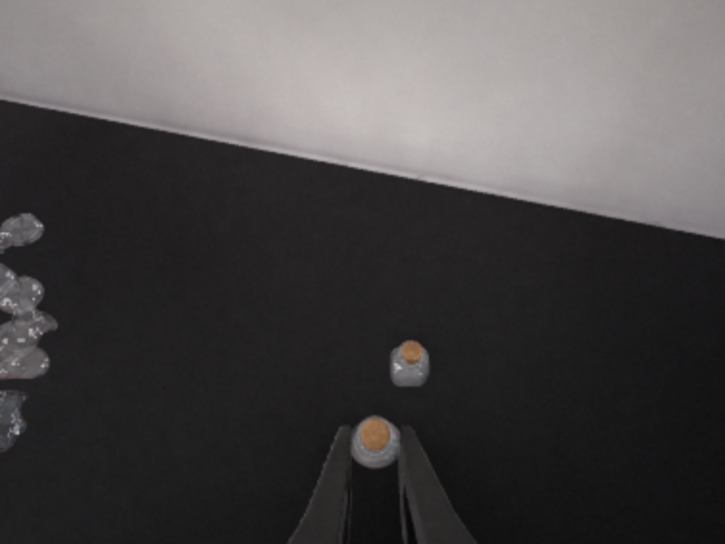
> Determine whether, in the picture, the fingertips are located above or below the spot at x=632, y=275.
Below.
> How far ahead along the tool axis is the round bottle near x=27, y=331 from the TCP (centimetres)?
About 6.4 cm.
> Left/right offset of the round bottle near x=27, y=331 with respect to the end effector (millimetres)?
161 mm left.
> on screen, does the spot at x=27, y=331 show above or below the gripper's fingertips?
Above.
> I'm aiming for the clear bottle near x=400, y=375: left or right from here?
Right.
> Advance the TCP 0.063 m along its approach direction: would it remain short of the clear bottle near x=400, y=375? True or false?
False.
